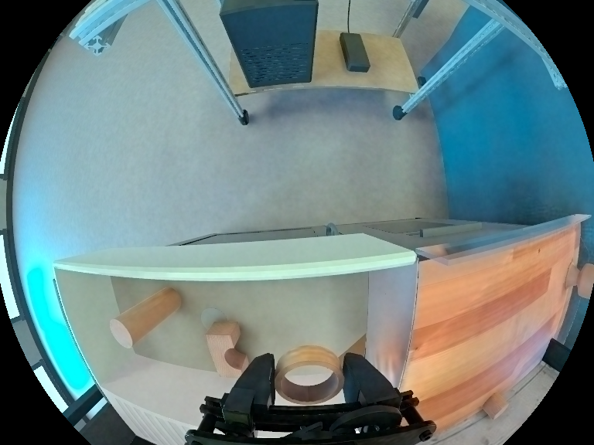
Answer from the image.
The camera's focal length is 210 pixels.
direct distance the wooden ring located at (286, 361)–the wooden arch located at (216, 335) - 11.2 cm
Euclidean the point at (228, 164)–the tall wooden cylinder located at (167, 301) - 53.9 cm
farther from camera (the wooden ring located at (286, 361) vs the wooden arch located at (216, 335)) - the wooden arch
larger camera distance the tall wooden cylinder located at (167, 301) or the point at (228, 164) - the point at (228, 164)
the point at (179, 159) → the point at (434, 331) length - 79.1 cm
